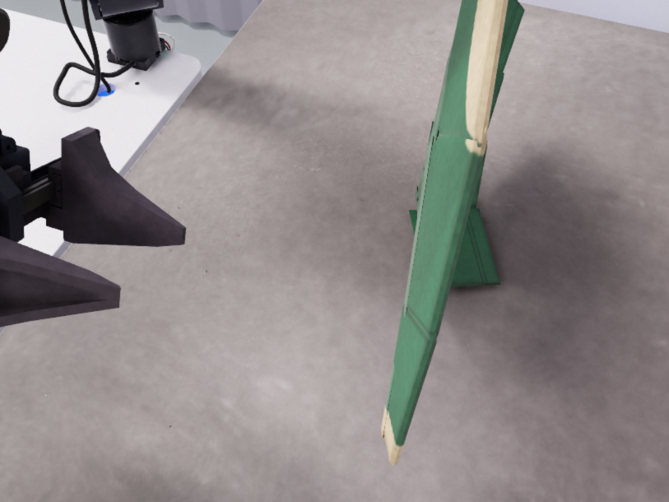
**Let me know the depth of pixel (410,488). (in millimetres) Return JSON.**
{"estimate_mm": 444}

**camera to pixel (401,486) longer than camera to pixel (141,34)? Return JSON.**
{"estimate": false}

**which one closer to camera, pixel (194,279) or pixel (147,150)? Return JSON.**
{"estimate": "pixel (194,279)"}

